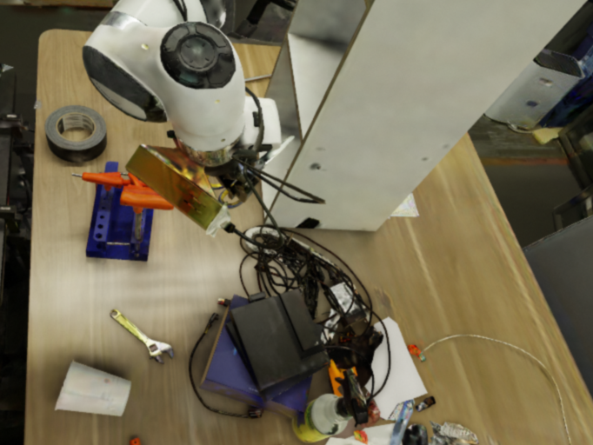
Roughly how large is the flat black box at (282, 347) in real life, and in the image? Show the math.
Actual size ≈ 15.4 cm
Edges: (263, 299), (294, 377)
Size in pixels = √((294 − 263)² + (377 − 299)²) = 84 px
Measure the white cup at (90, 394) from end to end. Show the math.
Actual size ≈ 11.0 cm
Edges: (62, 384), (125, 407)
Size in pixels = √((125 − 62)² + (407 − 384)²) = 67 px
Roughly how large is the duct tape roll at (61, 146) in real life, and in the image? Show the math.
Actual size ≈ 13.6 cm
Edges: (75, 105), (75, 162)
Size in pixels = 162 − 105 = 57 px
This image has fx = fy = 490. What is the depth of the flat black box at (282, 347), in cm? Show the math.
Distance = focal length × actual size ÷ size in pixels = 490 × 15.4 ÷ 84 = 89.8 cm
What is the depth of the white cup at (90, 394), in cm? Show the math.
Distance = focal length × actual size ÷ size in pixels = 490 × 11.0 ÷ 67 = 80.4 cm
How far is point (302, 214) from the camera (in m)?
1.119
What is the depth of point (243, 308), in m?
0.911
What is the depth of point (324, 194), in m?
1.051
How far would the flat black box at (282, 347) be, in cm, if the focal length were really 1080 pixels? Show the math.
Distance = focal length × actual size ÷ size in pixels = 1080 × 15.4 ÷ 84 = 198.0 cm
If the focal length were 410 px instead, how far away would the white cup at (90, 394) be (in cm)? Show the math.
Distance = focal length × actual size ÷ size in pixels = 410 × 11.0 ÷ 67 = 67.3 cm
